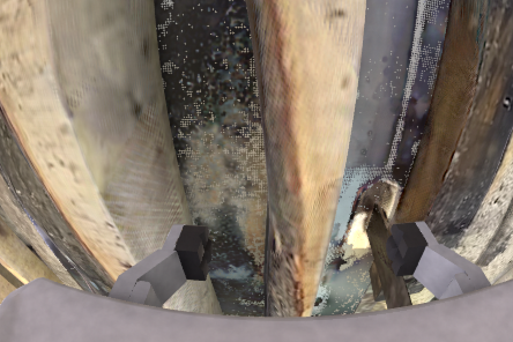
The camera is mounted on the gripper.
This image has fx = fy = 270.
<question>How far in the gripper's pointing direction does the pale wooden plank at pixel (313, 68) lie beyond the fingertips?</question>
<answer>2.3 cm ahead.</answer>
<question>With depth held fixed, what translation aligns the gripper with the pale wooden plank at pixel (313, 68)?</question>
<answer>Approximately 0.4 cm right and 6.5 cm up.</answer>
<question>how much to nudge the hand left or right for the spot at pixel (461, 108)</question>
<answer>Something like 13.2 cm right.</answer>
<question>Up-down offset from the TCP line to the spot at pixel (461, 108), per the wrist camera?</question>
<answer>3.6 cm up in the wrist view.</answer>
